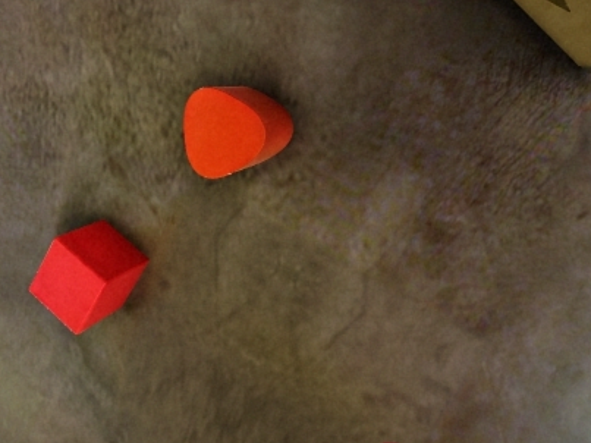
larger camera distance the point at (201, 421) or the orange rounded triangle block at pixel (226, 148): the point at (201, 421)
larger camera distance the point at (173, 288) or the point at (260, 81): the point at (173, 288)
larger camera distance the point at (98, 442) or the red cube at pixel (90, 289): the point at (98, 442)
the point at (68, 9) depth from viewpoint: 26.5 centimeters
camera depth of the point at (79, 53): 26.9 centimeters
range the red cube at pixel (90, 289) to the orange rounded triangle block at pixel (226, 148): 10.1 centimeters
distance between the point at (260, 81) and the point at (68, 9): 11.3 centimeters
